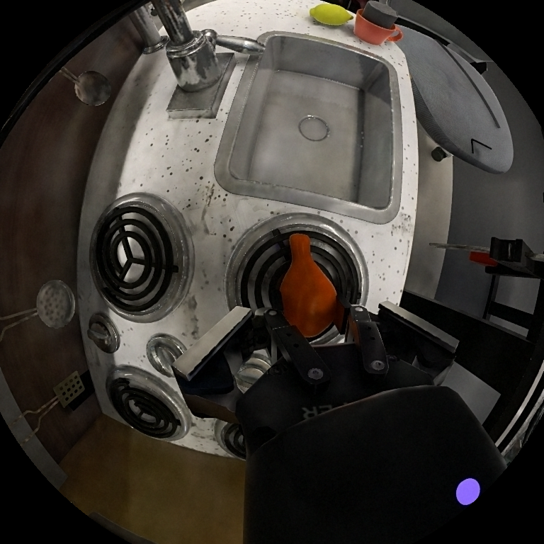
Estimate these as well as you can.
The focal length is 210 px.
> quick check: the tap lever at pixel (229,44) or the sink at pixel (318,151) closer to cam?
The nearer one is the tap lever.
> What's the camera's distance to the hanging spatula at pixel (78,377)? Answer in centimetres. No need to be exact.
The depth is 14 centimetres.
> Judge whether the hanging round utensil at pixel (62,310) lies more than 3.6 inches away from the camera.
yes
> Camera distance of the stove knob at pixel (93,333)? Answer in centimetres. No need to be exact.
Estimated at 18 centimetres.
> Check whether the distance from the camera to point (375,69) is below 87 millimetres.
no
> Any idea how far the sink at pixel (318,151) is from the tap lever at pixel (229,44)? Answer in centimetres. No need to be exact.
Roughly 17 centimetres.
